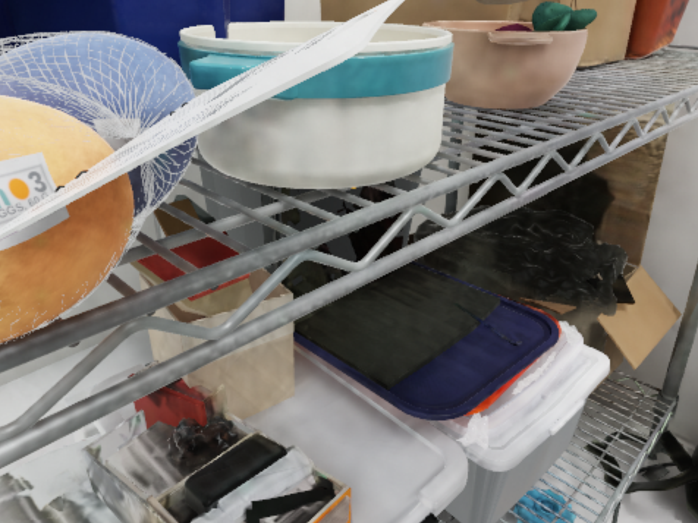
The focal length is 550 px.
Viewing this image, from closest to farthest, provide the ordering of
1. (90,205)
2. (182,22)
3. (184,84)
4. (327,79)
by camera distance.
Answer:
(90,205) < (184,84) < (327,79) < (182,22)

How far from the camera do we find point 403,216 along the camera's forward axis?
219 mm

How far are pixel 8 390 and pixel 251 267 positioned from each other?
1.316 m

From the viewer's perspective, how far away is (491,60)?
0.351m

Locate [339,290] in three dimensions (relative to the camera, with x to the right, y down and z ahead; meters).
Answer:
(-0.003, 0.010, 0.201)

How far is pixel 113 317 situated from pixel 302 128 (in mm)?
105

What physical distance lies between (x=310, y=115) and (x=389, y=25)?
117 millimetres

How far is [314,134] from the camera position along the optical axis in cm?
21.3

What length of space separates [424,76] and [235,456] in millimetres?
454

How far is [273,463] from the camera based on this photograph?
0.552 meters

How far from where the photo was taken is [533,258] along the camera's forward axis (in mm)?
918

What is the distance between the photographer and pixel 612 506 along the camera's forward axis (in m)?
0.787

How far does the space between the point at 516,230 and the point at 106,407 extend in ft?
3.024

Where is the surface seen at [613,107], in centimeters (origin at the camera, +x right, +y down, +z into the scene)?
(20.1, -11.7, 40.2)

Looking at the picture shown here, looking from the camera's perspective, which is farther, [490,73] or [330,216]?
[490,73]

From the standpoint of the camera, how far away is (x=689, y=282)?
957 millimetres

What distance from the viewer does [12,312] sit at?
114 mm

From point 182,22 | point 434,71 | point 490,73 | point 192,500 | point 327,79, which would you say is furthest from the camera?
point 192,500

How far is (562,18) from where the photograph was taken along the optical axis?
35.6cm

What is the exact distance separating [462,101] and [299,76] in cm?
35.0

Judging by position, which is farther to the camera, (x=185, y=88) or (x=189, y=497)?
(x=189, y=497)

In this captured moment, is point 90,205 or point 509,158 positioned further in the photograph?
point 509,158

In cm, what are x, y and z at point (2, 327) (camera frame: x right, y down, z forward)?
(-7.0, 1.3, 11.6)
